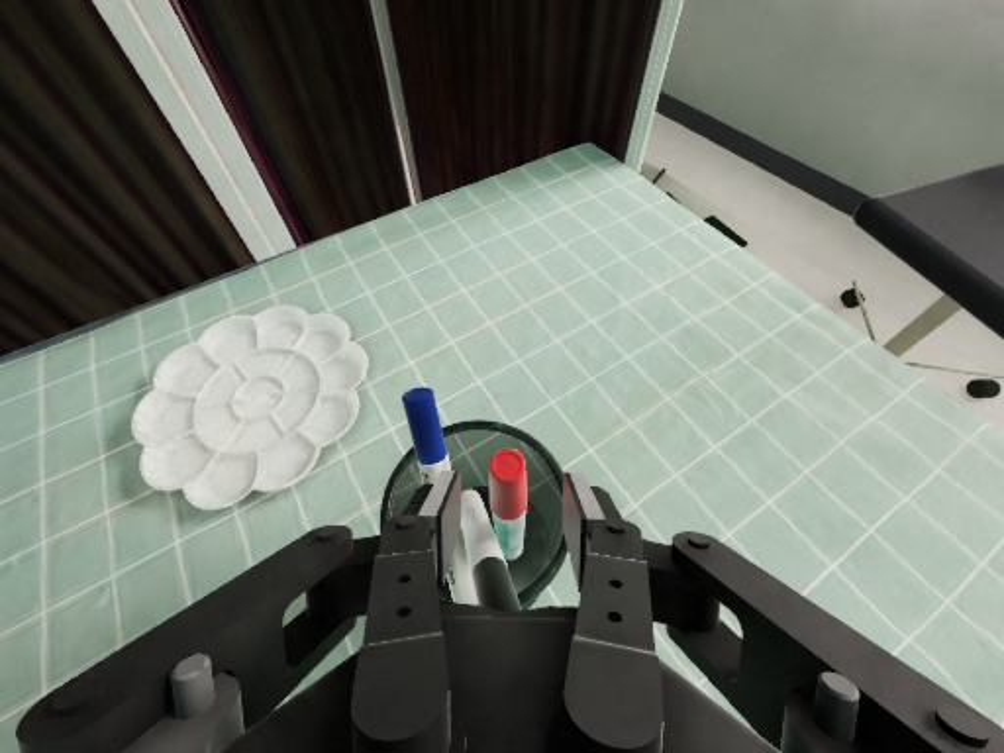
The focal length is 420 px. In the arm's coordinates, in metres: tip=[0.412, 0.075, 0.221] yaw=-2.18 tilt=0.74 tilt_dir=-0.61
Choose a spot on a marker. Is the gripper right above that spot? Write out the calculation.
Marker: pixel (508, 540)
Going straight down, the gripper lands at: (512, 570)
Error right in the picture ≈ -0.002 m
Error up in the picture ≈ 0.006 m
Picture right, in the arm's axes = (cos(yaw), sin(yaw)) = (cos(-2.18), sin(-2.18)) = (-0.572, -0.820)
Picture up, in the arm's axes = (-sin(yaw), cos(yaw)) = (0.820, -0.572)
Move = error right · picture right + error up · picture up = -0.002 · (-0.572, -0.820) + 0.006 · (0.820, -0.572) = (0.006, -0.002) m
Goal = tip + move = (0.412, 0.075) + (0.006, -0.002) = (0.418, 0.073) m
Distance to move = √(0.006² + (-0.002)²) = 0.006 m
Lined up (within 0.02 m)? 0.006 < 0.02, so yes
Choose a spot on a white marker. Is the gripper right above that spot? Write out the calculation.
White marker: pixel (473, 508)
Going straight down, the gripper lands at: (512, 570)
Error right in the picture ≈ -0.022 m
Error up in the picture ≈ 0.025 m
Picture right, in the arm's axes = (cos(yaw), sin(yaw)) = (cos(-2.18), sin(-2.18)) = (-0.572, -0.820)
Picture up, in the arm's axes = (-sin(yaw), cos(yaw)) = (0.820, -0.572)
Move = error right · picture right + error up · picture up = -0.022 · (-0.572, -0.820) + 0.025 · (0.820, -0.572) = (0.033, 0.004) m
Goal = tip + move = (0.412, 0.075) + (0.033, 0.004) = (0.445, 0.079) m
Distance to move = √(0.033² + 0.004²) = 0.033 m
Lined up (within 0.02 m)? 0.033 ≥ 0.02, so no
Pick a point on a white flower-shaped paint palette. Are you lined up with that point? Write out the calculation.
White flower-shaped paint palette: pixel (224, 401)
Going straight down, the gripper lands at: (512, 570)
Error right in the picture ≈ -0.232 m
Error up in the picture ≈ 0.122 m
Picture right, in the arm's axes = (cos(yaw), sin(yaw)) = (cos(-2.18), sin(-2.18)) = (-0.572, -0.820)
Picture up, in the arm's axes = (-sin(yaw), cos(yaw)) = (0.820, -0.572)
Move = error right · picture right + error up · picture up = -0.232 · (-0.572, -0.820) + 0.122 · (0.820, -0.572) = (0.233, 0.120) m
Goal = tip + move = (0.412, 0.075) + (0.233, 0.120) = (0.645, 0.195) m
Distance to move = √(0.233² + 0.120²) = 0.262 m
Lined up (within 0.02 m)? 0.262 ≥ 0.02, so no
